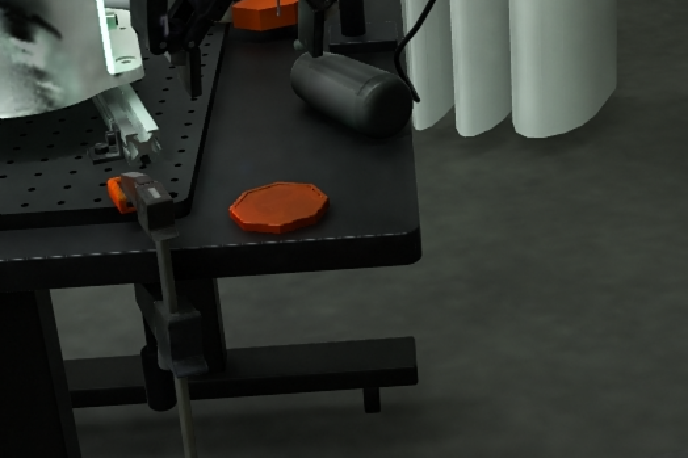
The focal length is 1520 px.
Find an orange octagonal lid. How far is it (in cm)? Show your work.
Position in the image: (284, 208)
Edge pixels: (230, 208), (327, 208)
Apparent size = 327 − 230 = 97 px
Physical size ≈ 6.7 cm
Depth = focal length × physical size / apparent size = 1520 × 6.7 / 97 = 105.0 cm
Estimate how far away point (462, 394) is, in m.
2.31
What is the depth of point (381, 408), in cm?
229.3
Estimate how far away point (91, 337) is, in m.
2.53
